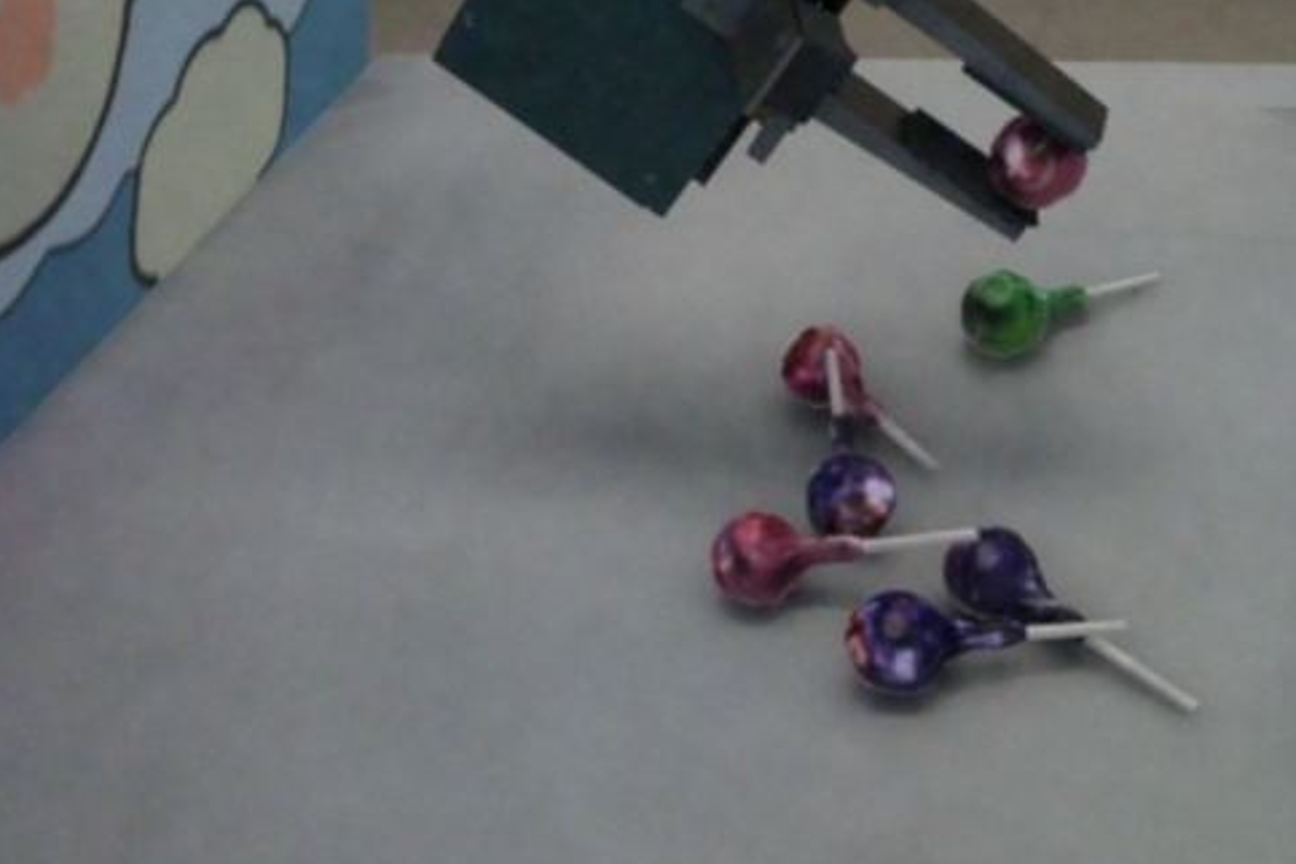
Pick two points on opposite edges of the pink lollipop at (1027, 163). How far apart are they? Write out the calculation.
Actual span ≈ 2.6 cm
Endpoints: (993, 142), (1074, 193)
Span in the image = √((1074 − 993)² + (193 − 142)²) = 96 px
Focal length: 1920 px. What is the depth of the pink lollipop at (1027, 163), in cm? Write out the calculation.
Depth = focal length × actual span ÷ span in the image = 1920 × 2.6 ÷ 96 = 52.0 cm
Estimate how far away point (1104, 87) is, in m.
0.821
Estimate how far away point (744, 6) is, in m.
0.521
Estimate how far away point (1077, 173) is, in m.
0.530
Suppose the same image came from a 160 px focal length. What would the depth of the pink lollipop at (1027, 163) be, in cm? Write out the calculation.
Depth = focal length × actual span ÷ span in the image = 160 × 2.6 ÷ 96 = 4.3 cm
